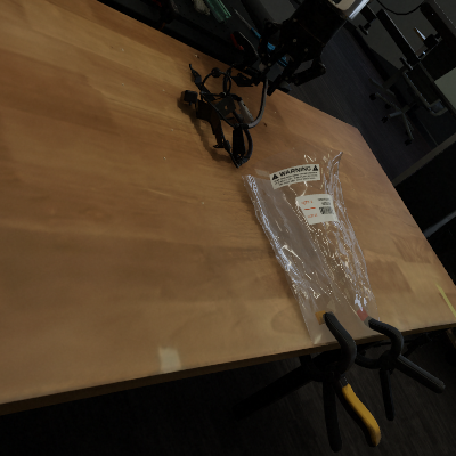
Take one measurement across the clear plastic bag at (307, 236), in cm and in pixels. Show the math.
Actual size ≈ 28.1 cm
Endpoints: (288, 149), (331, 341)
Apparent size = sqrt((331 - 288)^2 + (341 - 149)^2) = 197 px
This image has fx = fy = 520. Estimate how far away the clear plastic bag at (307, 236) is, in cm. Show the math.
Distance from the camera = focal length * actual size / apparent size = 520 * 28.1 / 197 = 74.2 cm
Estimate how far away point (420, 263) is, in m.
1.17
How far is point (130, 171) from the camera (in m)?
0.62
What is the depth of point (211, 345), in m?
0.54
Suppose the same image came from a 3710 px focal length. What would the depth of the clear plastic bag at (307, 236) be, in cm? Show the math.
Distance from the camera = focal length * actual size / apparent size = 3710 * 28.1 / 197 = 529.2 cm
